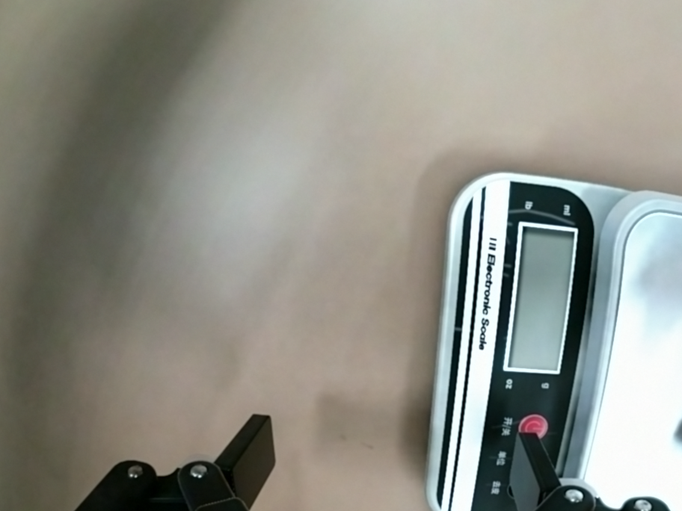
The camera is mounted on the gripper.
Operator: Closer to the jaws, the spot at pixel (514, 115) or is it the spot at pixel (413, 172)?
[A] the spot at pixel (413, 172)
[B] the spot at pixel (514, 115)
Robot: A
